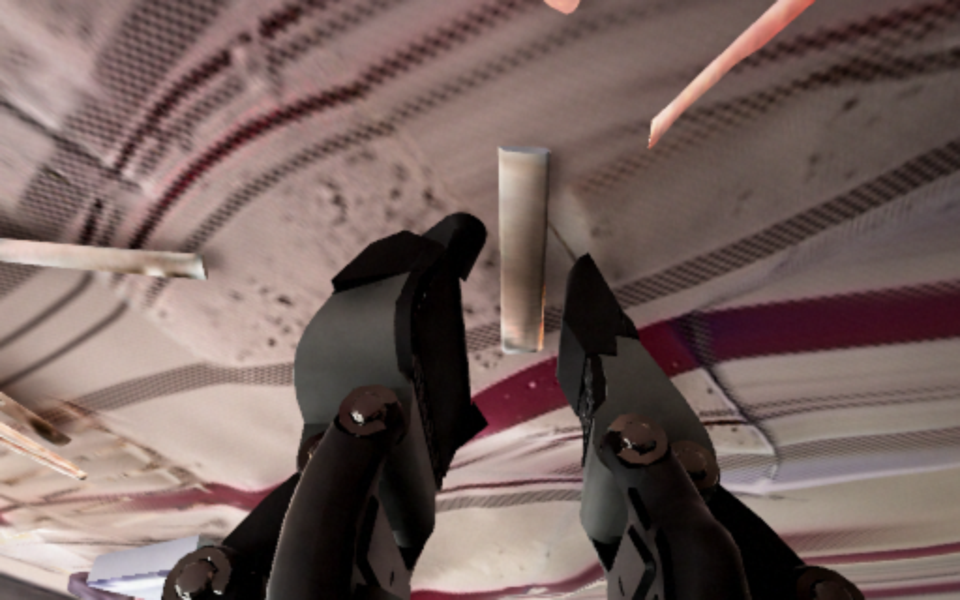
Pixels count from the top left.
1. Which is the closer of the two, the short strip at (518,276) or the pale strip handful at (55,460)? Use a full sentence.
Out of the short strip at (518,276) and the pale strip handful at (55,460), closest to the camera is the short strip.
